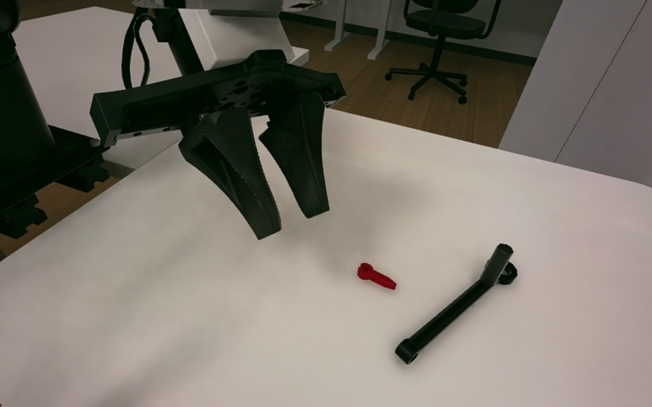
Measured from the camera, the farther of the spot at pixel <49, 120> and the red clip at pixel <363, 272> is the spot at pixel <49, 120>.
The black rod at pixel <403, 349> and the red clip at pixel <363, 272> are 2.9 in apart.
Looking through the camera, the black rod at pixel <403, 349> is about 10.0 in away.
From the lens, the spot at pixel <538, 63> is about 43.7 in away.
The spot at pixel <68, 376> and the spot at pixel <111, 335> are 1.3 in apart.
In this image, the depth of the spot at pixel <111, 335> is roughly 10.1 in.
